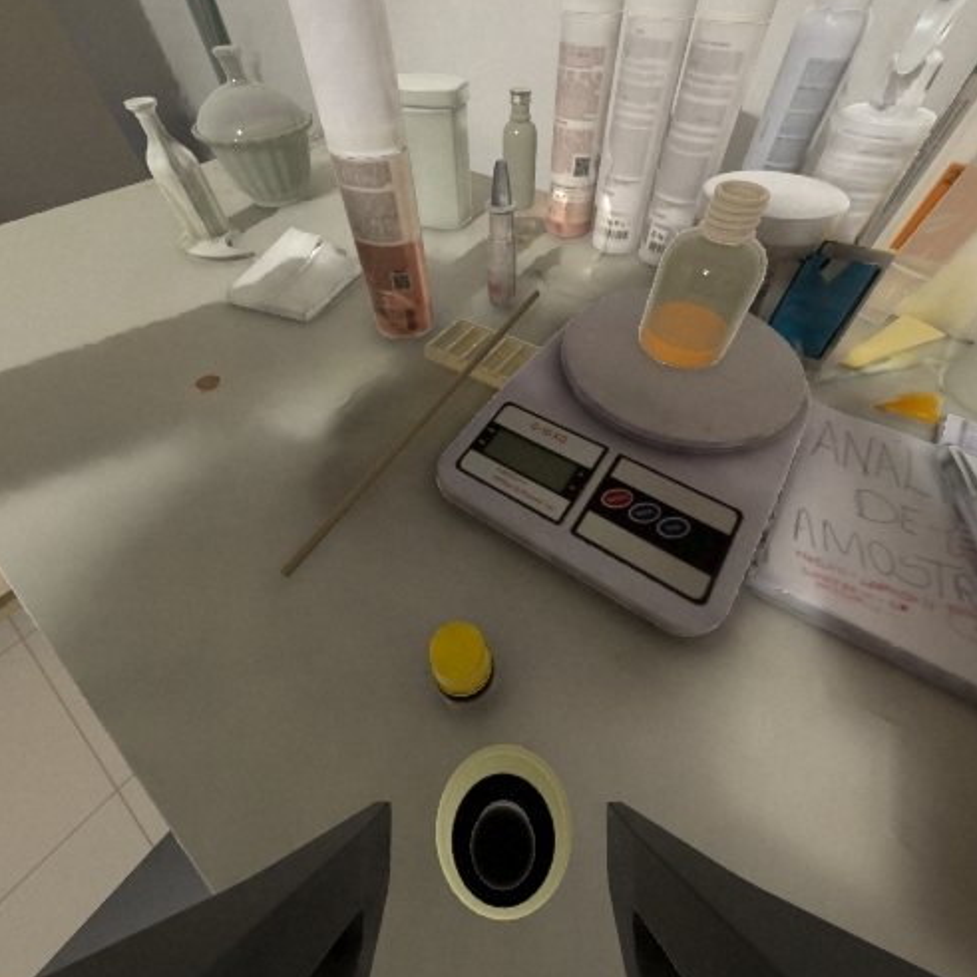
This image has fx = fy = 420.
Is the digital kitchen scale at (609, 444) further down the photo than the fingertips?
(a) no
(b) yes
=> a
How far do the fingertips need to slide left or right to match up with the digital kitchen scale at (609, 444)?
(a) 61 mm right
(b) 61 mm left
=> a
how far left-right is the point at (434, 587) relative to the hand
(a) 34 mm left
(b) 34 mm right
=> a
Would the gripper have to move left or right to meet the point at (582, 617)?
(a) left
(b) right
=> b
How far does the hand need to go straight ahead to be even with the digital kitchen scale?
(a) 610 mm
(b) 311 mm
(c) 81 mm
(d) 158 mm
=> d
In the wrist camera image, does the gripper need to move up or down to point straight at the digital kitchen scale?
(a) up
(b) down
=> a
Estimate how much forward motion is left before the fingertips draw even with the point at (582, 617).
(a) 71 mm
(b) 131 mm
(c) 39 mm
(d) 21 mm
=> b
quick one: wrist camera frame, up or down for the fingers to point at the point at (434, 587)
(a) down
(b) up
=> b
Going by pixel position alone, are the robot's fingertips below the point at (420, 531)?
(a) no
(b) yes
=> b
